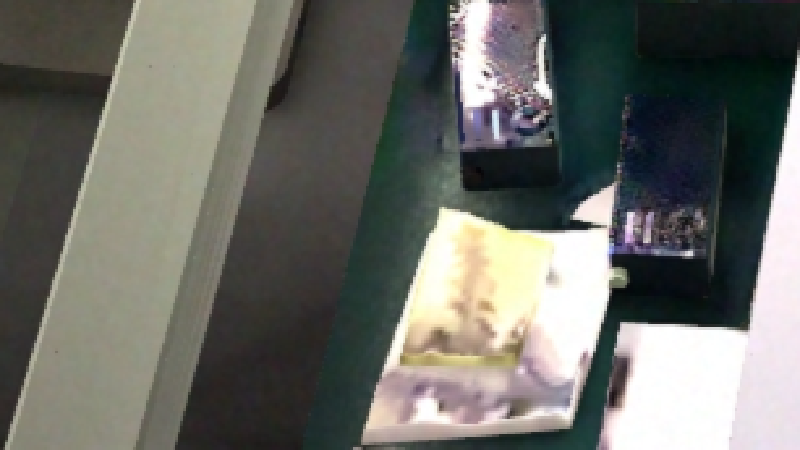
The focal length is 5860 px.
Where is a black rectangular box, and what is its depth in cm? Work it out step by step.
Location: (505, 124)
Edges: (455, 96), (556, 87)
Size in the image = √((556 − 455)² + (96 − 87)²) = 101 px
True size ≈ 7.2 cm
Distance from the camera = focal length × true size / size in the image = 5860 × 7.2 / 101 = 417.7 cm
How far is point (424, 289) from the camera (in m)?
4.074
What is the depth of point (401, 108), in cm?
423.1
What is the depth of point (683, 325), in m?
4.094
